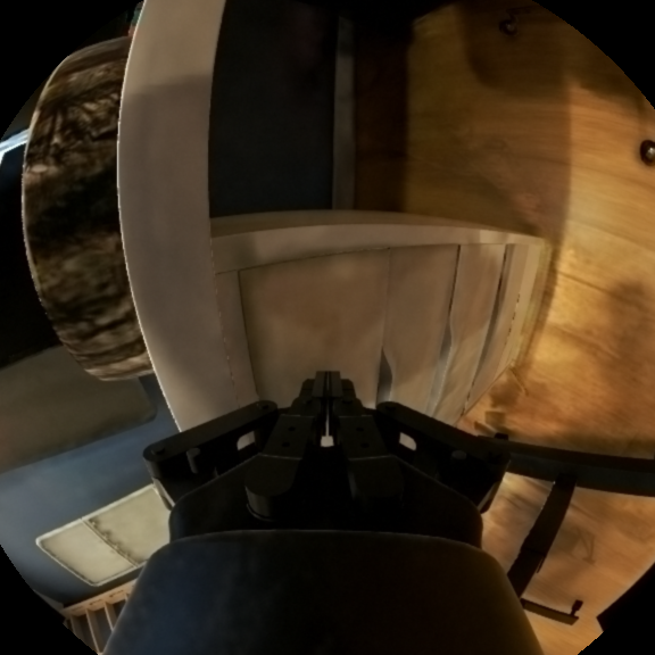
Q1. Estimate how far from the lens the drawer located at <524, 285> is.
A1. 46.3 cm

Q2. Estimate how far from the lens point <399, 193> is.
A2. 81.8 cm

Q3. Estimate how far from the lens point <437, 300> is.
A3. 24.0 cm

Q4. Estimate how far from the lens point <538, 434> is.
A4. 58.6 cm

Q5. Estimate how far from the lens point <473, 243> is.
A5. 25.7 cm

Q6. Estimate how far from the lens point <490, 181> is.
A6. 55.6 cm

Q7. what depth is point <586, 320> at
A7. 43.7 cm

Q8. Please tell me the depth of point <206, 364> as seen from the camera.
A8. 11.1 cm

